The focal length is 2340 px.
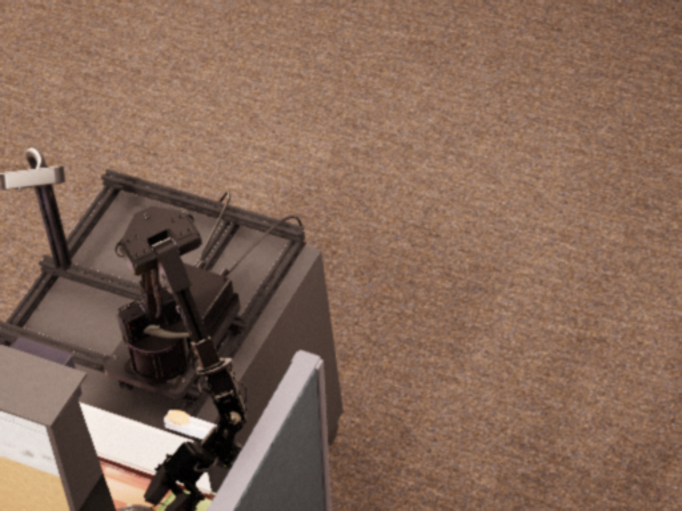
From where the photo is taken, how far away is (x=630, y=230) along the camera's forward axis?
14.107ft

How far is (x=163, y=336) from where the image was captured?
10.997 ft

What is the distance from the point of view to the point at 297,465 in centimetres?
319.5

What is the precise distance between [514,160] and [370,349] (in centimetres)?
52.8

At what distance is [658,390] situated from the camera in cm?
404.4

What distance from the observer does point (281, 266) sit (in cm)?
362.7

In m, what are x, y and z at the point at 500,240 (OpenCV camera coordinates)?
(0.293, -0.028, 4.312)

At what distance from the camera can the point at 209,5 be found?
4.819 meters

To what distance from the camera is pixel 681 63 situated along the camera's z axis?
458.6cm

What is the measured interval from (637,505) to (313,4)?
1410 millimetres

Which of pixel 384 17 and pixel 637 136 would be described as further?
pixel 384 17

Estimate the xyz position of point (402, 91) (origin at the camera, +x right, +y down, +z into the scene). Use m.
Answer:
(0.122, -0.323, 4.600)

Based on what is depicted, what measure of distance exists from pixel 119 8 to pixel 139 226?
1.776 meters

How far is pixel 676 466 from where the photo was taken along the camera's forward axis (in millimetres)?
3933

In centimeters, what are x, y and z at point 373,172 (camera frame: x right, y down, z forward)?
(6.2, -15.9, 445.7)

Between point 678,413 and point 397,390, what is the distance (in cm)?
48.8

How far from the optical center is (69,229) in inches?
174.18

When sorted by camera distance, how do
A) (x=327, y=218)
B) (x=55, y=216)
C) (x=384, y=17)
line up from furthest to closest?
(x=384, y=17)
(x=327, y=218)
(x=55, y=216)

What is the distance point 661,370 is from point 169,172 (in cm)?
105.0

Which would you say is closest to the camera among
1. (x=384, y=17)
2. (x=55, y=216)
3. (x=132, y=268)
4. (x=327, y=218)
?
(x=132, y=268)

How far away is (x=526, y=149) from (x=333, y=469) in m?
0.824

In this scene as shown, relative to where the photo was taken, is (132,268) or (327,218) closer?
(132,268)

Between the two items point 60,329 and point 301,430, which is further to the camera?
point 60,329
